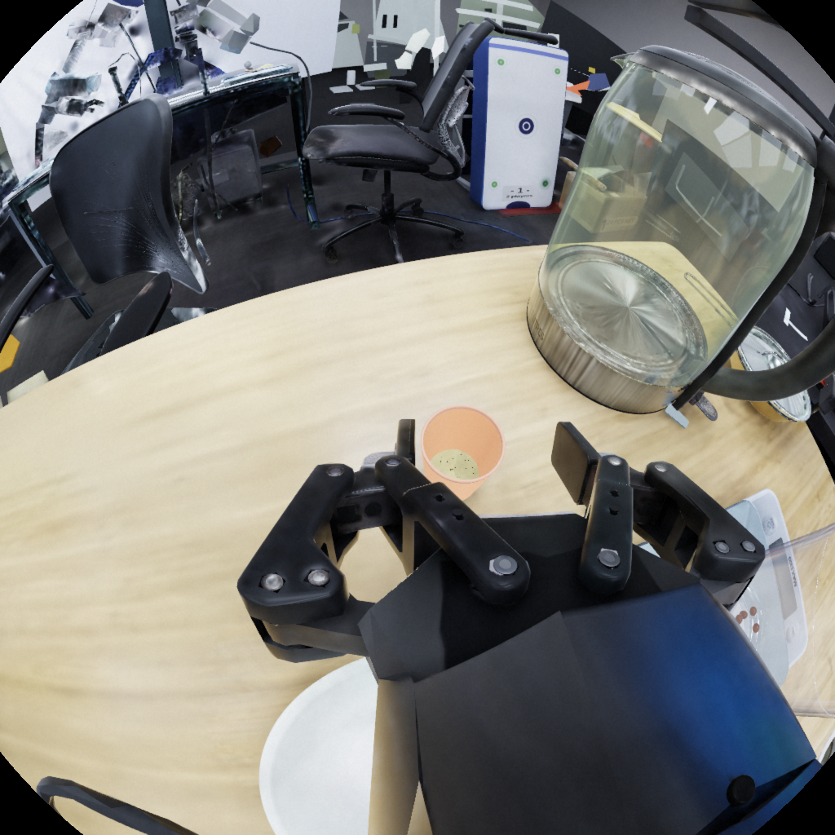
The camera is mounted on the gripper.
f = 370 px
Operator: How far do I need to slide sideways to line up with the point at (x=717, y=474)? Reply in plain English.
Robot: Just about 205 millimeters to the right.
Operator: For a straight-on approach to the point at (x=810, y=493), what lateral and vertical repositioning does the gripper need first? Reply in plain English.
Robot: It needs 359 millimeters to the right and 77 millimeters down.
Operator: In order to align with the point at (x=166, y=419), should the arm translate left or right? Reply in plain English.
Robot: I'm going with left.
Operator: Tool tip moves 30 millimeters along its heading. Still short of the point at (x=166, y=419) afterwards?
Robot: Yes
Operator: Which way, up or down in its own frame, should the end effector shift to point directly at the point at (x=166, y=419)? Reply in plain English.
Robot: For pointing at the point at (x=166, y=419), the required vertical shift in the gripper's frame is down.
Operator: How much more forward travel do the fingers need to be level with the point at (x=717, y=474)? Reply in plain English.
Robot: Around 34 millimeters forward.
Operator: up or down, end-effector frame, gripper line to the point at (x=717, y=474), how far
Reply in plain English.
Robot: Jog 53 millimeters down.
